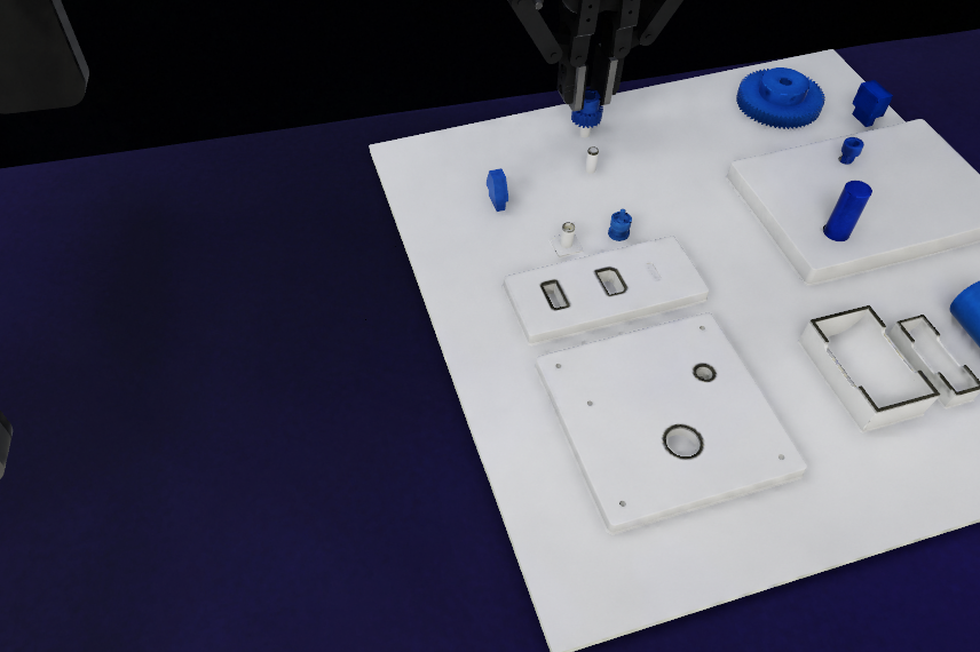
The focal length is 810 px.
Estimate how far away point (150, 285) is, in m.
0.528
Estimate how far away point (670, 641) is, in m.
0.385
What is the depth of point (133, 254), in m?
0.545
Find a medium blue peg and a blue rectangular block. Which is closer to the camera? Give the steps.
Medium blue peg: at (847, 212), depth: about 49.3 cm
Blue rectangular block: at (869, 109), depth: about 58.5 cm
Comparison: 49.3 < 58.5
Closer to the camera: medium blue peg
